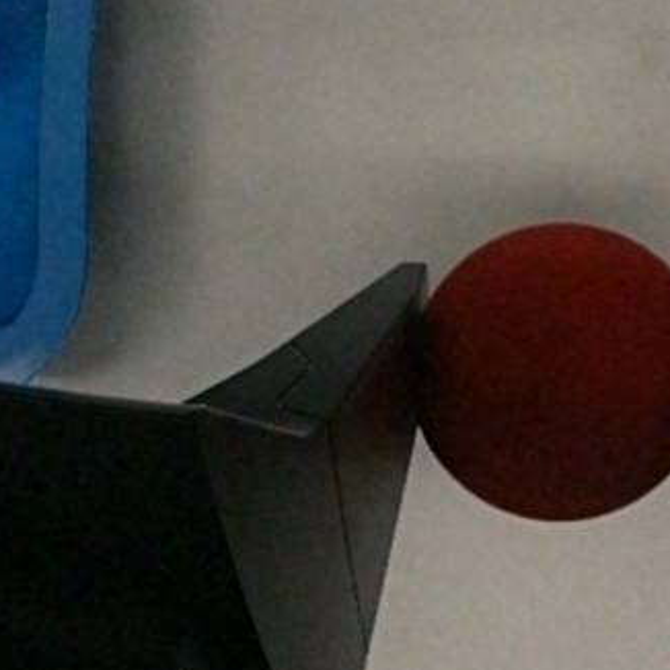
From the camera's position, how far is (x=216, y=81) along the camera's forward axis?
19.3 cm

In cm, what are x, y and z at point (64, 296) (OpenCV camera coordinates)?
(-6.4, -0.7, 16.5)

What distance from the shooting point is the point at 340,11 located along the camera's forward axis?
0.614 feet

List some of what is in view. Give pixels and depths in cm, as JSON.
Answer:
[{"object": "red button", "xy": [549, 393], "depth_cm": 8.5}]

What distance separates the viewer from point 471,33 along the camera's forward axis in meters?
0.179

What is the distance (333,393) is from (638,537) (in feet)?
0.425

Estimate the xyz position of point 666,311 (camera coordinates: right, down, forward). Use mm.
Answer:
(40, -2, 83)

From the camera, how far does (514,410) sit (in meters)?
0.086

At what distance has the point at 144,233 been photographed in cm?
19.5

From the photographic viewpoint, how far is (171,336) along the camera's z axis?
192 mm

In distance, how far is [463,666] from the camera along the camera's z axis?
0.568 feet

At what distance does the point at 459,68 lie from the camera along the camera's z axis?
180mm
